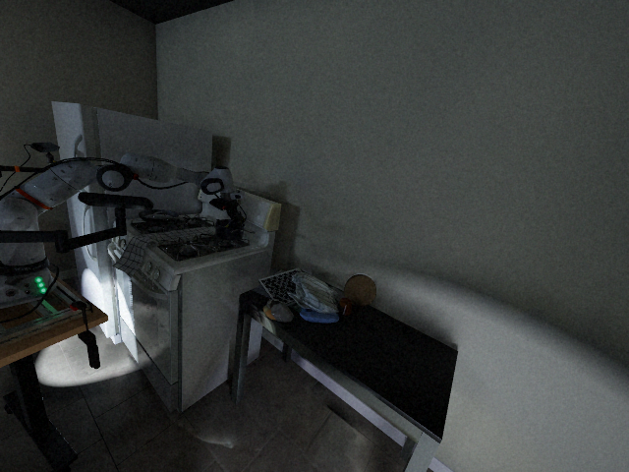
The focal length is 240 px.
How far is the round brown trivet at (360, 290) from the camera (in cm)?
134.5
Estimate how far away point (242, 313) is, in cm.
126.1
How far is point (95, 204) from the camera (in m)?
0.682
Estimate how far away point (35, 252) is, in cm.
91.8
